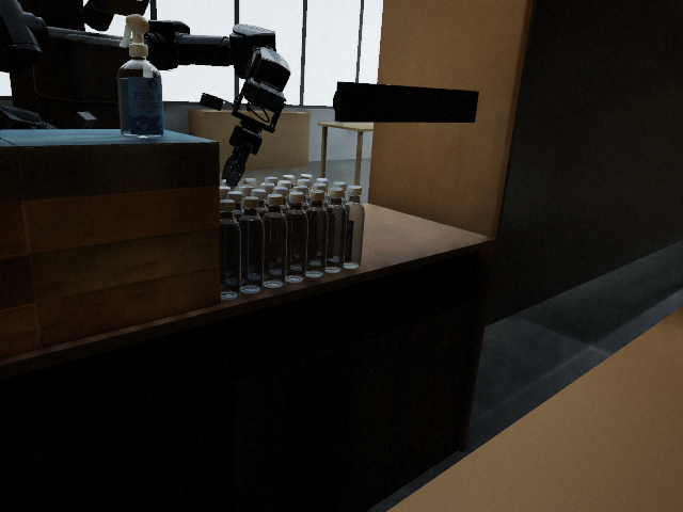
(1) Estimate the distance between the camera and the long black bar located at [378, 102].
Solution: It's roughly 1.21 metres from the lens.
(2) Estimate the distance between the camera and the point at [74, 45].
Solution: It's roughly 1.33 metres from the lens.
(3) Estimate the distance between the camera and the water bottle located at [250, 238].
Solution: It's roughly 1.09 metres from the lens.
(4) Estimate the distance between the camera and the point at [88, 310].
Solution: It's roughly 0.90 metres from the lens.
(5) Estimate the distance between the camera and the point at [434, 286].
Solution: It's roughly 1.64 metres from the lens.
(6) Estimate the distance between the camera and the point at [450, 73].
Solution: It's roughly 1.73 metres from the lens.
